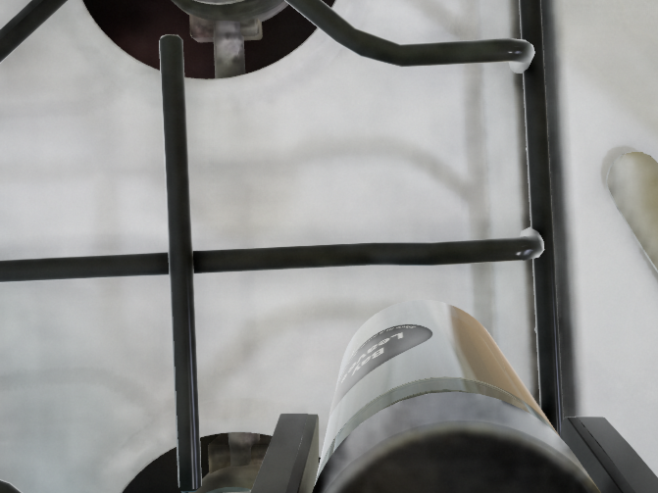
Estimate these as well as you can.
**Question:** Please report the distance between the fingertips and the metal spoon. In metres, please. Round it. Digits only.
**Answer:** 0.13

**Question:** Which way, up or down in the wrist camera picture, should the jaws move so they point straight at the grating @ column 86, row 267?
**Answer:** up

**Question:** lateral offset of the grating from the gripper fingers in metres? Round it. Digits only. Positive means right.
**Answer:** -0.10

